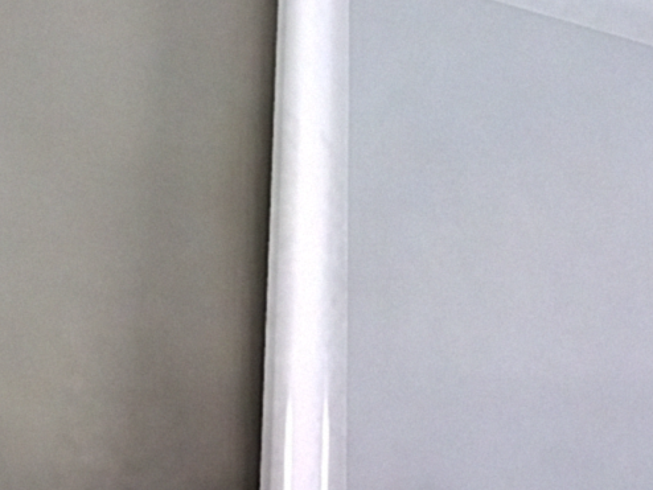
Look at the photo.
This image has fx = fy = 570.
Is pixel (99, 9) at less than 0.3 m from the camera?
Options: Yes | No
Yes
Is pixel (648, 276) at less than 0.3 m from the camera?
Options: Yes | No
Yes
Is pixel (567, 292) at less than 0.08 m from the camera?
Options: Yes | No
No
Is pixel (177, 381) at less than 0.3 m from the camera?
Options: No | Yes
Yes
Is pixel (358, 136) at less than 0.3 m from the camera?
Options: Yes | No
Yes
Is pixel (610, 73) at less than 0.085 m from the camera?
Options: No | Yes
No
